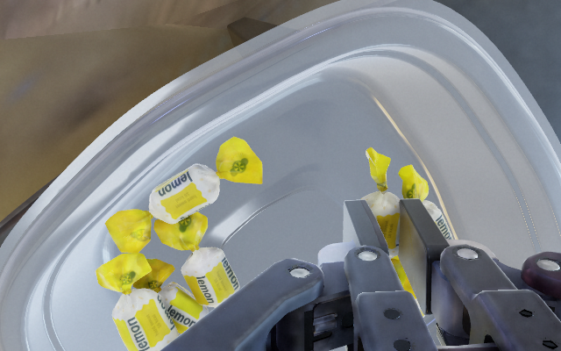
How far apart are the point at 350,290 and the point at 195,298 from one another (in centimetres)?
8.9

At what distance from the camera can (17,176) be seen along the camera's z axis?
897 millimetres

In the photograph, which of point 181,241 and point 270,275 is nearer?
point 270,275

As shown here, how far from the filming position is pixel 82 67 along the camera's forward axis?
0.854 meters

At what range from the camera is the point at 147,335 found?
0.567ft

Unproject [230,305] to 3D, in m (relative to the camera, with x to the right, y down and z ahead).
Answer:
(-0.011, 0.028, 0.105)

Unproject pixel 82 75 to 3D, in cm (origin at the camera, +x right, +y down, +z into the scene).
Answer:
(-34.9, -17.5, 85.9)

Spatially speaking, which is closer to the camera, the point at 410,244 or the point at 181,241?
the point at 410,244

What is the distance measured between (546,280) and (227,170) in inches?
4.07

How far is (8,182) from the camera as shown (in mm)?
897

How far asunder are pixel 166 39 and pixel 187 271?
0.756 metres

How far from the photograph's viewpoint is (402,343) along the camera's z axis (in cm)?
8.5

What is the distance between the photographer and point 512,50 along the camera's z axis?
0.188 m

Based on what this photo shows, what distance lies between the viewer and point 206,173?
171 millimetres

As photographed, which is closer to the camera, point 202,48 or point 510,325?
point 510,325

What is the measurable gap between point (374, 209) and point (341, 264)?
0.119 ft

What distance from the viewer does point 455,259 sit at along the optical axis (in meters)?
0.120

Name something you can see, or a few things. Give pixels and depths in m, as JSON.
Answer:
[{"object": "sweet", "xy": [171, 209], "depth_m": 0.170}]
